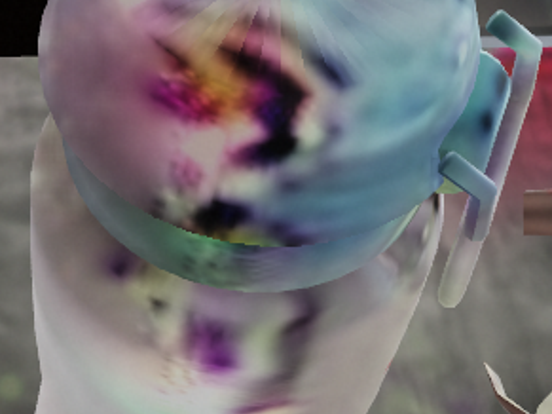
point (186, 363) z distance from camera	32.9 centimetres.
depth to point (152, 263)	31.7 centimetres.
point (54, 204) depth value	33.2 centimetres.
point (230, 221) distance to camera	29.3 centimetres.
